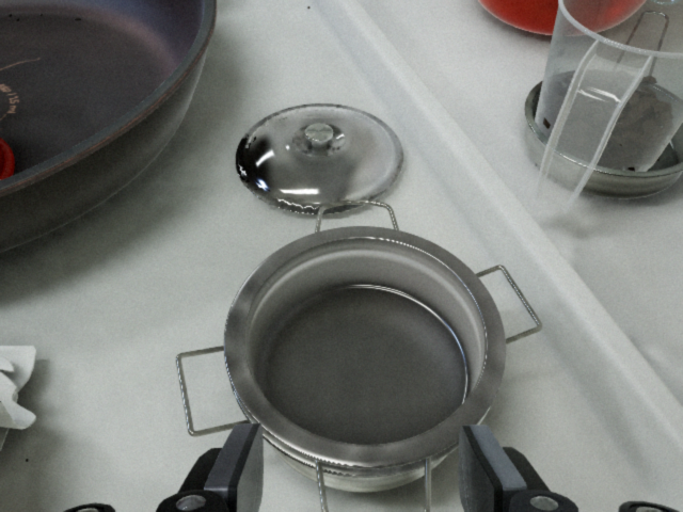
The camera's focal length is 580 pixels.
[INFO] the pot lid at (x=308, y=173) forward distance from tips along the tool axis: 5.9 in
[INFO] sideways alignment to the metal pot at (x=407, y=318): Right 0.9 in
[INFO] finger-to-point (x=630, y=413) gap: 4.6 in
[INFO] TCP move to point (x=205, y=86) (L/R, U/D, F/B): Left 3.6 in; up 5.5 in; forward 8.9 in
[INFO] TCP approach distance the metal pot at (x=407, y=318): 3.4 in
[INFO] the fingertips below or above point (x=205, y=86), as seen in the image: Below
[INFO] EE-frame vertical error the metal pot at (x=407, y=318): Up 0.8 in
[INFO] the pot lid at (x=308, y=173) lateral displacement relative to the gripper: Left 0.9 in
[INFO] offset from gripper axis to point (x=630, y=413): Right 4.0 in; down 0.4 in
